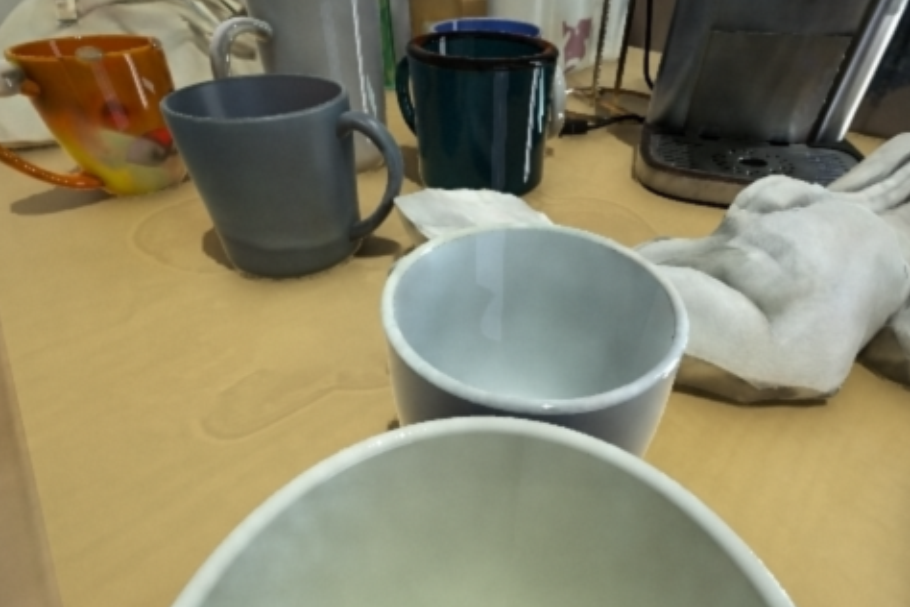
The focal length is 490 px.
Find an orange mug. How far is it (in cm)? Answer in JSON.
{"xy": [127, 73], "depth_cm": 30.6}
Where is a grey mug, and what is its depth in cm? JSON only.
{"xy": [300, 139], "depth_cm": 22.9}
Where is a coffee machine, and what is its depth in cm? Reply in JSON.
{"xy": [759, 45], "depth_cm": 36.7}
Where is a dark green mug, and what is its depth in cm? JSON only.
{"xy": [459, 93], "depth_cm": 30.5}
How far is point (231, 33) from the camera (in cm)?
30.3
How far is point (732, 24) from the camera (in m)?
0.364
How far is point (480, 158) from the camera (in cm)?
33.1
